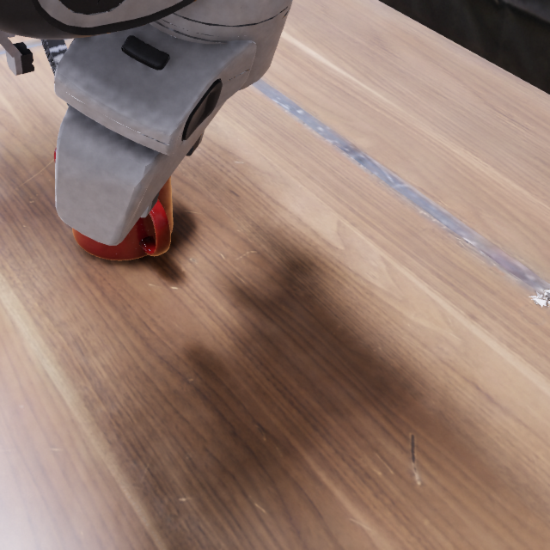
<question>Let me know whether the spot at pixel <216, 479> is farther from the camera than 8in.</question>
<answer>yep</answer>
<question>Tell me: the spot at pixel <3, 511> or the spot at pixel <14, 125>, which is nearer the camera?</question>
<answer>the spot at pixel <3, 511></answer>
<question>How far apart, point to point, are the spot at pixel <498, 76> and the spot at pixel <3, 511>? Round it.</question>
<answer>28in</answer>
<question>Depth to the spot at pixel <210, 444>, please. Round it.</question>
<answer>20in</answer>
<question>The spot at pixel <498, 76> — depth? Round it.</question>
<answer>35in</answer>
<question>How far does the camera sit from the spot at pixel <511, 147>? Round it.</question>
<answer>31in</answer>
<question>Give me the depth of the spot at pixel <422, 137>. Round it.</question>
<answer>31in</answer>
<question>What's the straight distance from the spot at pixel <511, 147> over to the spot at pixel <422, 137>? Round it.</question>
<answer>4in</answer>
